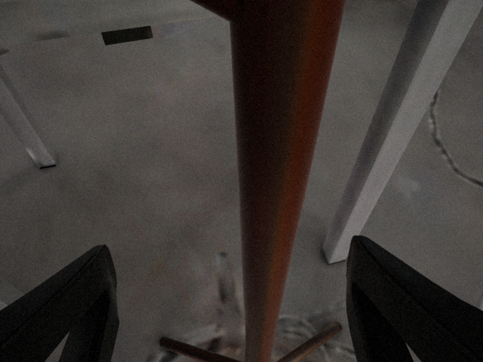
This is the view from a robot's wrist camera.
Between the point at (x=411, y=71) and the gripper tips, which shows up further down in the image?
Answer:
The gripper tips
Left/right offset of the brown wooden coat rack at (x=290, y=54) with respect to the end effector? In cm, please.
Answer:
Right by 1.8 cm
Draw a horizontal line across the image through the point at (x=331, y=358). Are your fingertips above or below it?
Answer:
Above
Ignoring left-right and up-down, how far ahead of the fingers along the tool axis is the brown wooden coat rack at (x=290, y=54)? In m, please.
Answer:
0.030 m
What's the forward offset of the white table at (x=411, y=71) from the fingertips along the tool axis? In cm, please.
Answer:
37.7 cm
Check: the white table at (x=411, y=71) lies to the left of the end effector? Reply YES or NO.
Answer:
NO
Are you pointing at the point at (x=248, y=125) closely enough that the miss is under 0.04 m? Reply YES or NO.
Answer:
YES
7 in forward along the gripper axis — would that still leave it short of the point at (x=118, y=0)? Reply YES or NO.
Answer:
YES
